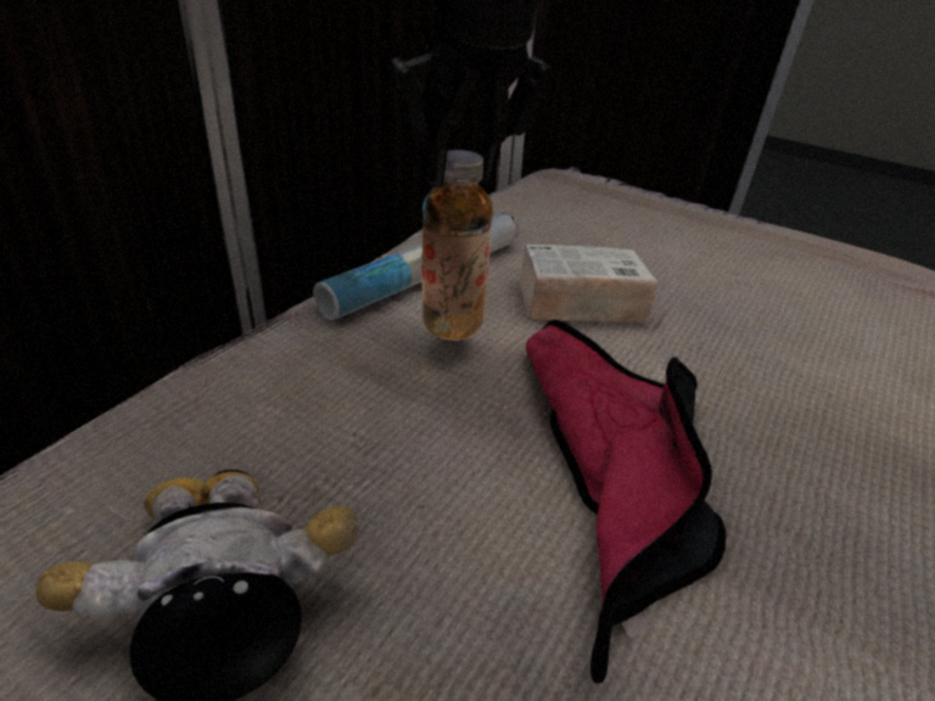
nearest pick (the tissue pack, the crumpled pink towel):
The crumpled pink towel.
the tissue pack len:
0.160 meters.
